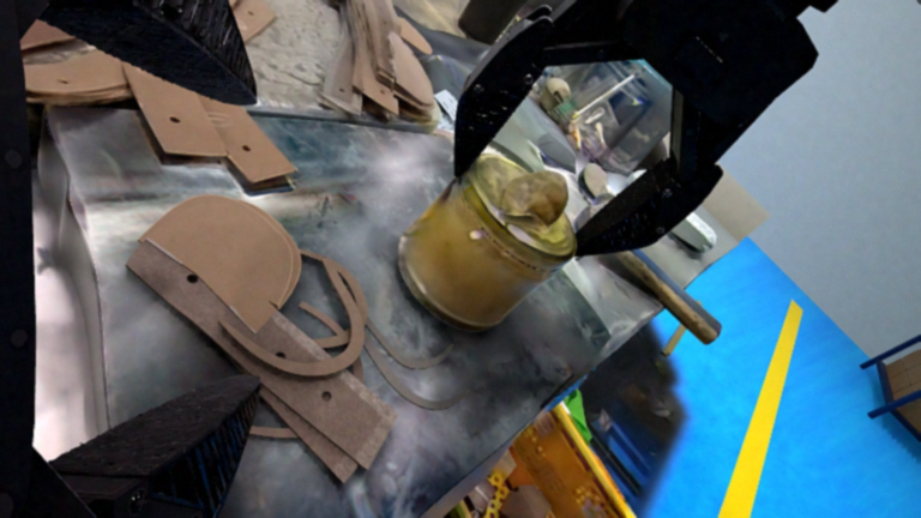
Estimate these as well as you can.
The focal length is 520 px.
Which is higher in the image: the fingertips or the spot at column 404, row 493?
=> In the image, the fingertips appear higher than the spot at column 404, row 493.
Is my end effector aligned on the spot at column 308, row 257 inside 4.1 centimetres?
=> Yes.
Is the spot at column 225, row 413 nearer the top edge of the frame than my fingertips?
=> No.
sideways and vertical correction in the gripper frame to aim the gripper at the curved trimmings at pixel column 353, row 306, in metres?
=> Go 0.009 metres right and 0.035 metres down.
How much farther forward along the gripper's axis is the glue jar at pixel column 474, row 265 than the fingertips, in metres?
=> Approximately 0.095 metres.
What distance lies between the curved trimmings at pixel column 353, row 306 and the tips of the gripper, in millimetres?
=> roughly 81 millimetres
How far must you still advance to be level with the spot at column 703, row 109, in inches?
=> That'd be 2.3 inches.
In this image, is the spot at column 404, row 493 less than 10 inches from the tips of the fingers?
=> Yes.
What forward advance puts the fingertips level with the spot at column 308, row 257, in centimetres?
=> Still 8.3 centimetres.
